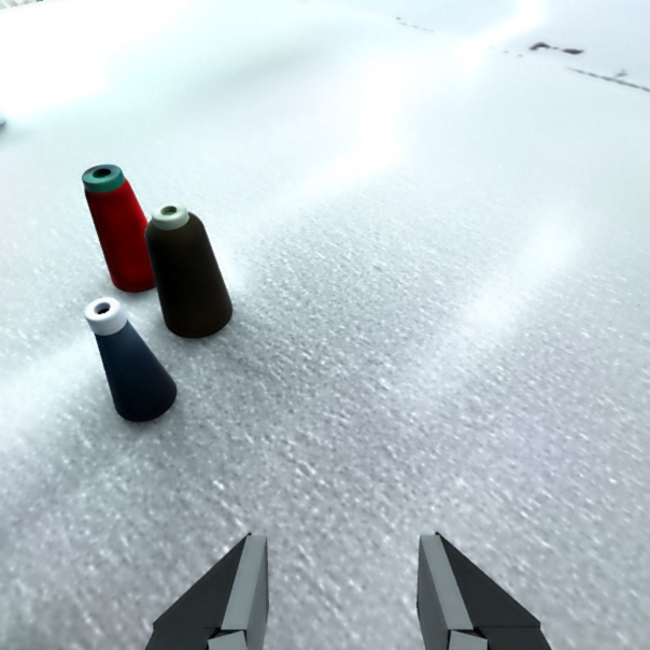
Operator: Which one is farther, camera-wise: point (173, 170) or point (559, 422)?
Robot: point (173, 170)
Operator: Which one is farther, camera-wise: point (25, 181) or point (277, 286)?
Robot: point (25, 181)
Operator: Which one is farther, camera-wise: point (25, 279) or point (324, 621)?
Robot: point (25, 279)
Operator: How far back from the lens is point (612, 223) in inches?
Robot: 18.8
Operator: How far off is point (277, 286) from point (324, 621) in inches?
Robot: 10.2
